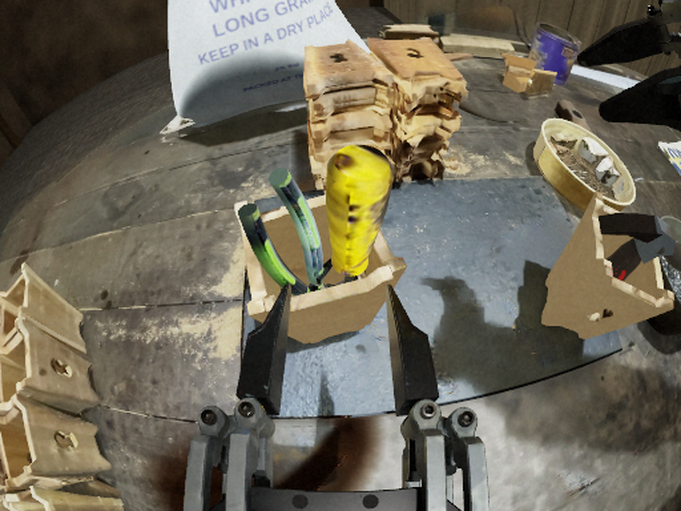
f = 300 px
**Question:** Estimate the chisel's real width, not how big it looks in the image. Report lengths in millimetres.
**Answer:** 34

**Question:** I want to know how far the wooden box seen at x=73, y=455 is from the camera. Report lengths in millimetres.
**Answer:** 213

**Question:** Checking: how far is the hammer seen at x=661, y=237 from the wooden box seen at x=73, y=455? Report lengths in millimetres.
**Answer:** 722

